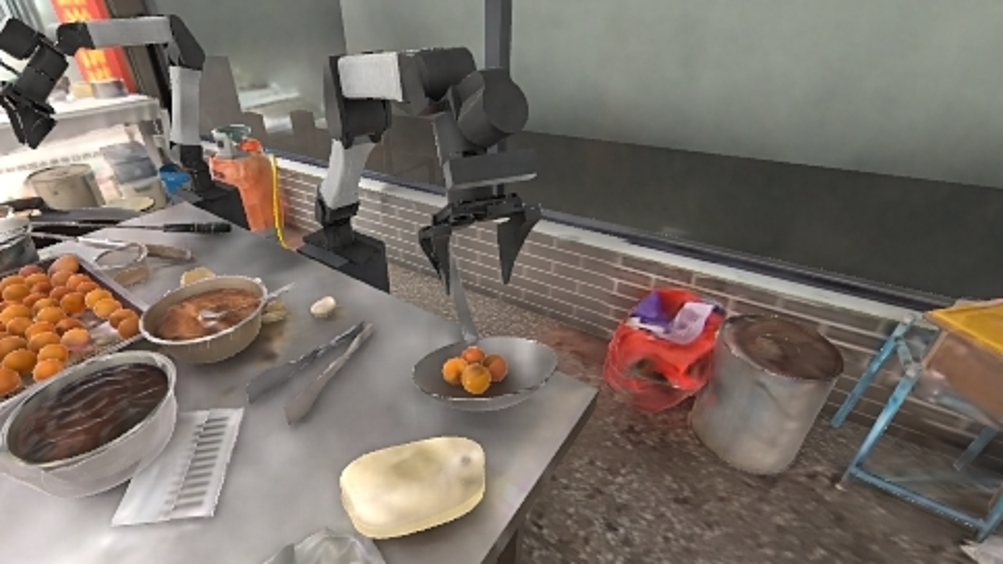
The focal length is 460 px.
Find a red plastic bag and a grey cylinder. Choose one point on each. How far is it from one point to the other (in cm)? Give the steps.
Red plastic bag: at (670, 353), depth ~ 147.4 cm
Grey cylinder: at (794, 374), depth ~ 125.2 cm
Offset in the image plane ~ 22.8 cm
Depth offset = 147.4 - 125.2 = 22.2 cm
Straight-line distance = sqrt(offset in the image plane**2 + depth offset**2) = sqrt(22.8**2 + 22.2**2) = 31.8 cm
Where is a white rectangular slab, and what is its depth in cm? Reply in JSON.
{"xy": [189, 480], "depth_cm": 54.4}
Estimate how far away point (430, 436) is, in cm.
59.3
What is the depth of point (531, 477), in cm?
53.9
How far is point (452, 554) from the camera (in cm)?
46.9
